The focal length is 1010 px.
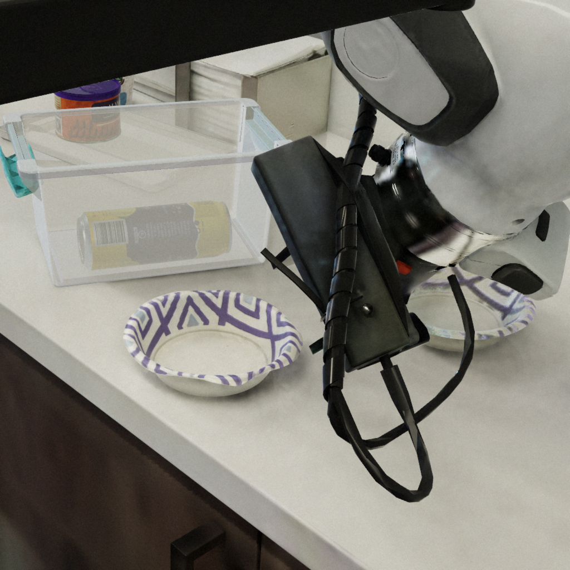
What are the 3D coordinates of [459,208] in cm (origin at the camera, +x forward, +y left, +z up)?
(54.4, -9.4, 4.1)

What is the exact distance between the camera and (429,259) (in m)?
0.59

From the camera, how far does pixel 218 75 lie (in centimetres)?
128.6

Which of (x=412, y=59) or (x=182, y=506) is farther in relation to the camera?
(x=182, y=506)

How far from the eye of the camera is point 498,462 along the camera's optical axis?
2.588ft

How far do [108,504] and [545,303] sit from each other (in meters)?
0.48

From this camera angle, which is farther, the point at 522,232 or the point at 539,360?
the point at 539,360

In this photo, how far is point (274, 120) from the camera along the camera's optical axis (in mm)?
1295

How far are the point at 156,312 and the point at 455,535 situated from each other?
13.20 inches

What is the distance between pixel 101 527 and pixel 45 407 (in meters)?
0.13

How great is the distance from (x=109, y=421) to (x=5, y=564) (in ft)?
1.36

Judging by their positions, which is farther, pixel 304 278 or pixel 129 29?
pixel 304 278

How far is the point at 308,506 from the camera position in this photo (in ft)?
2.40

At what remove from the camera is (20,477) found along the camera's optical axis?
1.11 meters

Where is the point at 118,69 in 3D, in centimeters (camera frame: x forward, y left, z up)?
(27.3, 4.5, 5.8)

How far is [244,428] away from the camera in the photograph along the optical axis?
0.81m

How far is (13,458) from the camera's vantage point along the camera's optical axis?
3.643 ft
